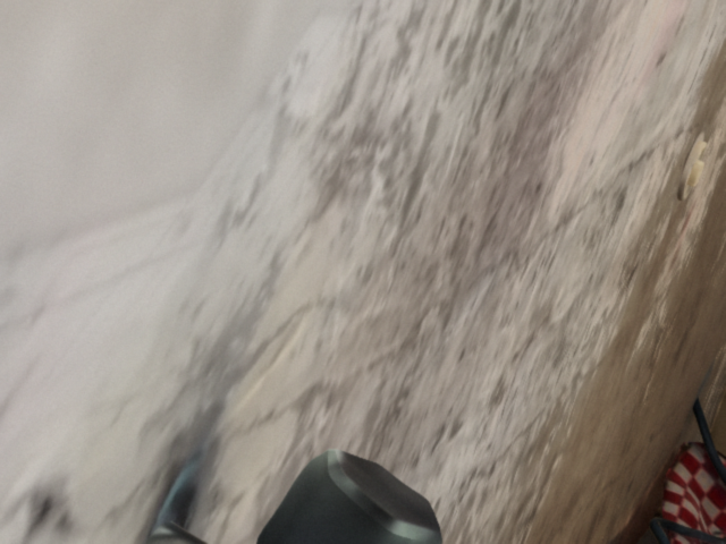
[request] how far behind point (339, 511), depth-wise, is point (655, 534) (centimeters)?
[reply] approximately 73.0 cm
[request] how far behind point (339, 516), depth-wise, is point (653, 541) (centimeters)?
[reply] approximately 79.1 cm
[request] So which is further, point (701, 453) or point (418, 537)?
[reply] point (701, 453)
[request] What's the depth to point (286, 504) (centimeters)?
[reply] approximately 46.2 cm
